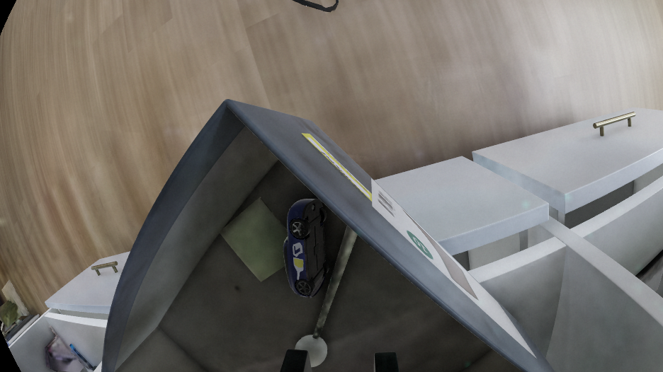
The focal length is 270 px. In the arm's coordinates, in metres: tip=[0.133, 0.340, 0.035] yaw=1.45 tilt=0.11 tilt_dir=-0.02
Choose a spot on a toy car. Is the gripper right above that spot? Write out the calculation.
Toy car: pixel (304, 219)
Going straight down, the gripper lands at: (351, 231)
Error right in the picture ≈ -0.027 m
Error up in the picture ≈ 0.019 m
Picture right, in the arm's axes = (cos(yaw), sin(yaw)) = (cos(1.45), sin(1.45)) = (0.121, 0.993)
Picture up, in the arm's axes = (-sin(yaw), cos(yaw)) = (-0.993, 0.121)
Move = error right · picture right + error up · picture up = -0.027 · (0.121, 0.993) + 0.019 · (-0.993, 0.121) = (-0.022, -0.025) m
Goal = tip + move = (0.133, 0.340) + (-0.022, -0.025) = (0.111, 0.315) m
Distance to move = √((-0.022)² + (-0.025)²) = 0.033 m
Lined up (within 0.02 m)? 0.033 ≥ 0.02, so no
